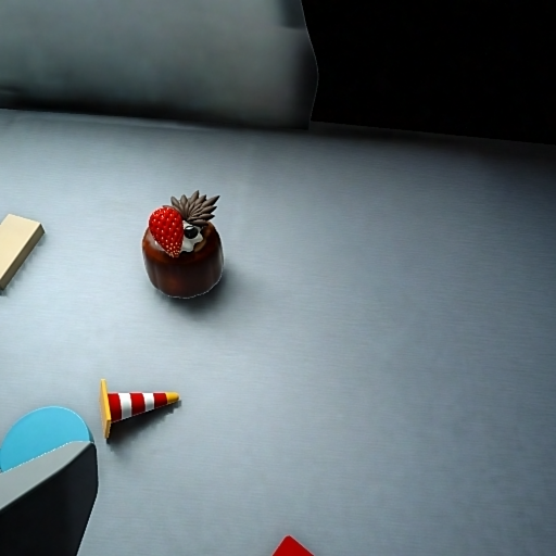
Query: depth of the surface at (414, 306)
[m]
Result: Roughly 0.417 m
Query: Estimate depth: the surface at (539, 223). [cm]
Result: Roughly 46.9 cm
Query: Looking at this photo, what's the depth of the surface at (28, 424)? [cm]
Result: Roughly 34.0 cm
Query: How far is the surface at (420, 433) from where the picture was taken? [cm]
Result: Roughly 36.3 cm
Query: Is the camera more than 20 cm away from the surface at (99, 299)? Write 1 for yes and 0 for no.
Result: 1
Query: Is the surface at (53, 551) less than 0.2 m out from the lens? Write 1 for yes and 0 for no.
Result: 1
